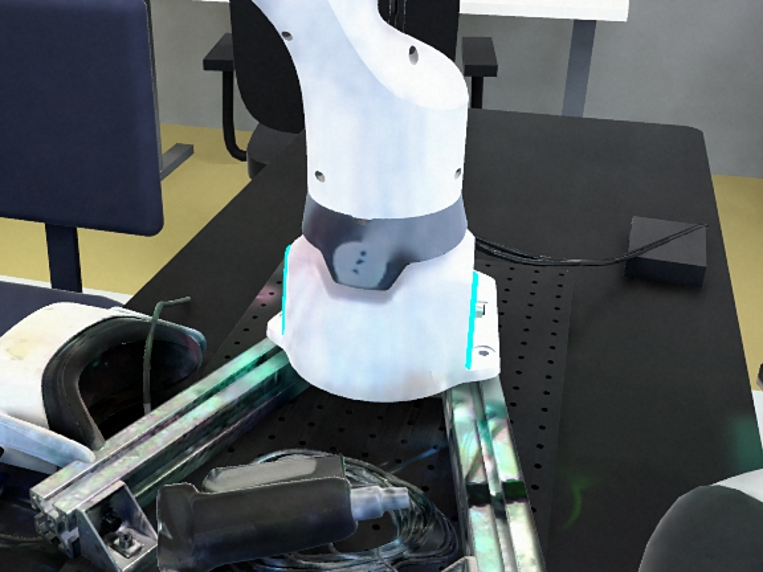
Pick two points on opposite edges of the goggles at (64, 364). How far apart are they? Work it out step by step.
Physical size: about 10.5 cm
Opposite edges: (24, 319), (109, 416)
Size in the image = sqrt((109 - 24)^2 + (416 - 319)^2) = 129 px
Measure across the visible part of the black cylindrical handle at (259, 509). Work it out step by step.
Physical size: about 14.2 cm
Opposite edges: (157, 532), (377, 483)
Size in the image = sqrt((377 - 157)^2 + (532 - 483)^2) = 225 px
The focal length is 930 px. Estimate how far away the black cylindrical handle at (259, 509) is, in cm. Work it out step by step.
Distance from the camera = focal length * physical size / size in the image = 930 * 14.2 / 225 = 58.7 cm
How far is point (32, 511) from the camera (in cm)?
67.7
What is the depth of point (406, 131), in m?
0.596
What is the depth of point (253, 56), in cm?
195.2
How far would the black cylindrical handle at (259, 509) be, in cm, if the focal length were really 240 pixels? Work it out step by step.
Distance from the camera = focal length * physical size / size in the image = 240 * 14.2 / 225 = 15.1 cm
